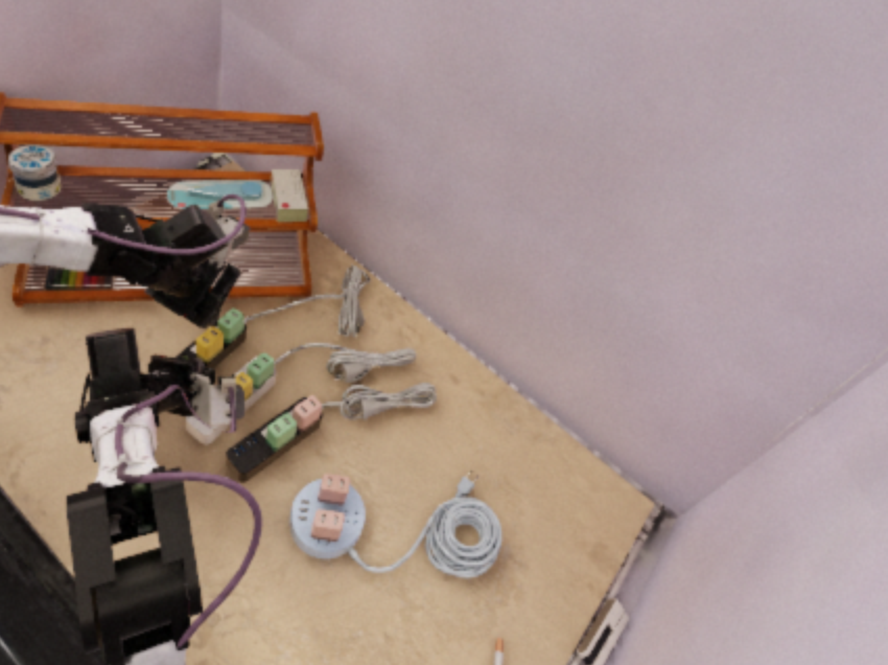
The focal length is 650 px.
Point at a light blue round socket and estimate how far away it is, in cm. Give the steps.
Pixel: (308, 509)
Edges: (290, 513), (363, 526)
Size in the image = √((363 − 290)² + (526 − 513)²) = 74 px
Actual size ≈ 10.8 cm
Distance from the camera = focal length × actual size / size in the image = 650 × 10.8 / 74 = 94.9 cm
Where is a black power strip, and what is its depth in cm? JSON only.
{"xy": [241, 459], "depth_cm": 97.9}
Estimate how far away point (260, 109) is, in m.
1.326
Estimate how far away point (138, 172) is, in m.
1.148
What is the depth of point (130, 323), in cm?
112.5
